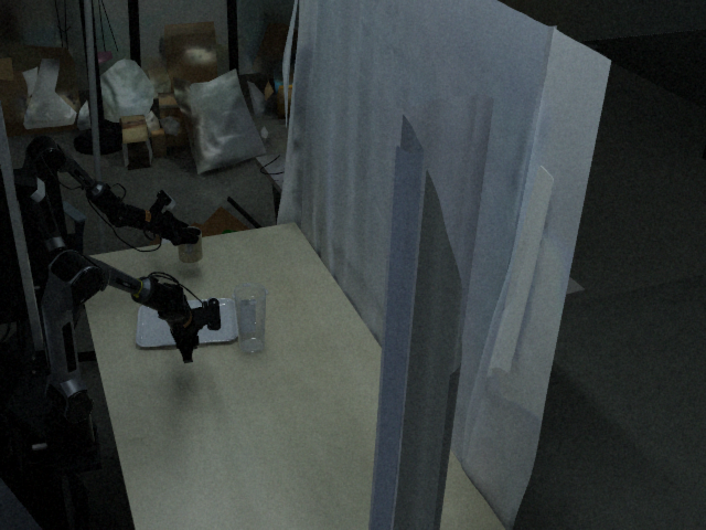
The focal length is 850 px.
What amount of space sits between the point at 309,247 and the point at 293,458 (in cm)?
89.9

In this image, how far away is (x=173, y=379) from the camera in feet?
6.74

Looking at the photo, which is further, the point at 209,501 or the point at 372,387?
the point at 372,387

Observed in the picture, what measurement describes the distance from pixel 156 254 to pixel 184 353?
26.96 inches

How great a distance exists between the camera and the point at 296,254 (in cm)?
256.9

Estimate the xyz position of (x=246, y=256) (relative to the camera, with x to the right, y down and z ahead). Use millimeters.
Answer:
(-321, -25, 2549)

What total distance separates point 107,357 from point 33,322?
0.24m

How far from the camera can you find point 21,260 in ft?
6.04

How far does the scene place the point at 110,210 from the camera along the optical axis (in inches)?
86.70

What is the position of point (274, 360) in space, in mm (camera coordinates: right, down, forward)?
(-199, 240, 2129)

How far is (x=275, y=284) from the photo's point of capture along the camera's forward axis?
95.49 inches

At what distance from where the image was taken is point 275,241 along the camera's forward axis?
2633 millimetres

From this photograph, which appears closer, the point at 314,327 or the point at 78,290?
the point at 78,290

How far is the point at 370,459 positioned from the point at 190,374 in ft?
1.69

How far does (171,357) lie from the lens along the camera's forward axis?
6.979 feet

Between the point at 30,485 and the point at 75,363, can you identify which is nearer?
the point at 75,363

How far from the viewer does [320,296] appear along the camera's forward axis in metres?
2.38
